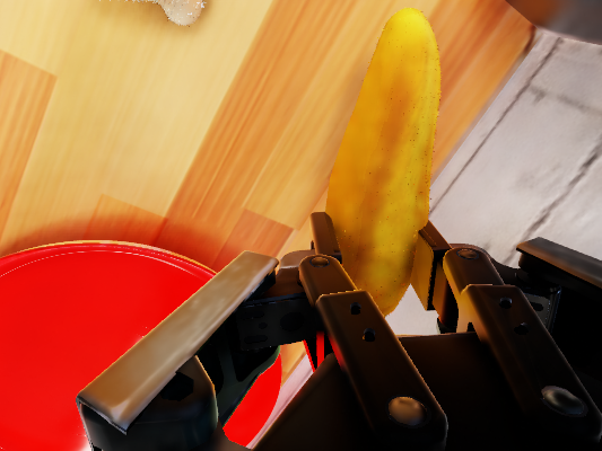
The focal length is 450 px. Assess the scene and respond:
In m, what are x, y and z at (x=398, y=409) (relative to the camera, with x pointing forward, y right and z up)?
(0.070, 0.015, -0.029)

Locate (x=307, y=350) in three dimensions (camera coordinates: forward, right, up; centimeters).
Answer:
(12.5, 0.2, -3.5)

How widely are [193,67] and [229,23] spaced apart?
0.073ft

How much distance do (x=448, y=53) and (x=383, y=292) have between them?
0.374 ft

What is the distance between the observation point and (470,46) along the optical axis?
0.199 m

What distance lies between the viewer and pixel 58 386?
237 mm

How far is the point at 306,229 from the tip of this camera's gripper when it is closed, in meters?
0.060

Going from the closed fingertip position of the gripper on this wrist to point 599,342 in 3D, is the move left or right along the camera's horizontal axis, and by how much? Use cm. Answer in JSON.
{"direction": "right", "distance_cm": 4.6}

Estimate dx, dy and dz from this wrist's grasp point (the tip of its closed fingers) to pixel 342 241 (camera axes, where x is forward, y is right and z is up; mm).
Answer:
(-20, -10, -3)

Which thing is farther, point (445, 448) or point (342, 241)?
point (342, 241)

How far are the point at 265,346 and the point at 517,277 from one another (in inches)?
2.80

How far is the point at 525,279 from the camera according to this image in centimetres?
12.2

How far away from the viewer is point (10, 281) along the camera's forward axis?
20.2 cm

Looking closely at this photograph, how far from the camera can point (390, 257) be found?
14.7 centimetres

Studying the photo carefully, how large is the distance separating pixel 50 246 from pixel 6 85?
64 mm

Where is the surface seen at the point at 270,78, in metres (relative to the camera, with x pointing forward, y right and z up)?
(0.186, -0.013, 0.062)

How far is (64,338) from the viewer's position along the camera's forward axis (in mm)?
222

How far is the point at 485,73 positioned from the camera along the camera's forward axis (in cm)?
20.6

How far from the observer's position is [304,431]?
75 mm

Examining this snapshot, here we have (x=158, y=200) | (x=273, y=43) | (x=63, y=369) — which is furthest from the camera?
(x=63, y=369)

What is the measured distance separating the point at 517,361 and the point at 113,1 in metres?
0.171

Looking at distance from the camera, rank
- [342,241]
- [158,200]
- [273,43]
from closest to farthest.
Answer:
1. [342,241]
2. [273,43]
3. [158,200]

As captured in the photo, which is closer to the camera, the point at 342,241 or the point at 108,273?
the point at 342,241

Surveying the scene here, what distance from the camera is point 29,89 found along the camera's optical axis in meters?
0.168

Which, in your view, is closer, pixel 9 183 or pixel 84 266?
pixel 9 183

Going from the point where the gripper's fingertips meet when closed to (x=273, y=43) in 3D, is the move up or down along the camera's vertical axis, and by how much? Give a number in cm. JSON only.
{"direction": "up", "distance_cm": 7.7}

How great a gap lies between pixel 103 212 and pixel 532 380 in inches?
7.10
